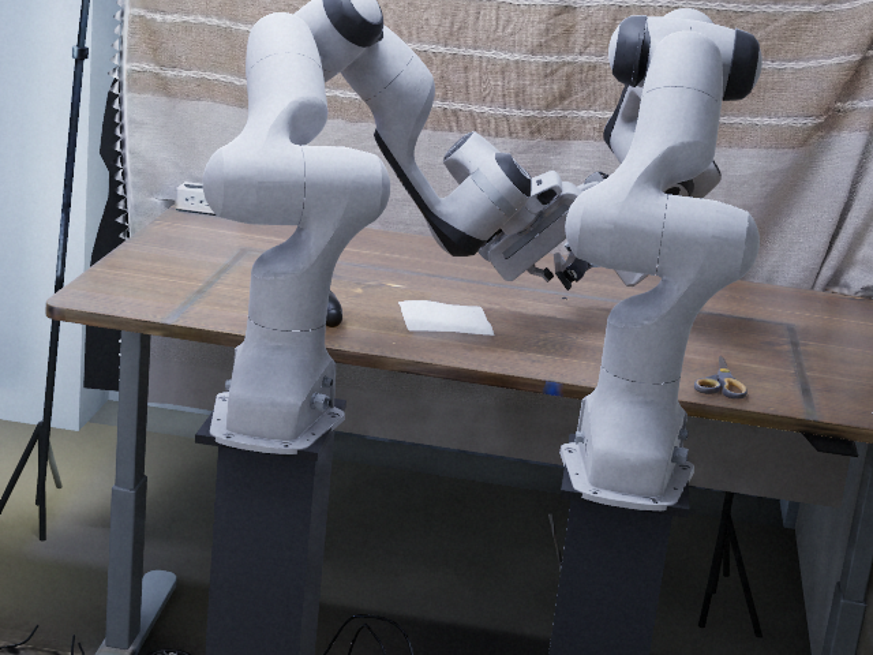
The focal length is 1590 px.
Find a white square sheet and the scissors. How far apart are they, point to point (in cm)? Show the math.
White square sheet: pixel (426, 318), depth ~ 274.4 cm
Scissors: pixel (720, 378), depth ~ 257.6 cm
Difference across the image ~ 49.0 cm
Depth difference = 274.4 - 257.6 = 16.8 cm
Total distance = sqrt(difference across the image**2 + depth difference**2) = sqrt(49.0**2 + 16.8**2) = 51.8 cm
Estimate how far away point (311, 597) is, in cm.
236.3
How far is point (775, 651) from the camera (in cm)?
353.4
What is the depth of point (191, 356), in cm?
341.5
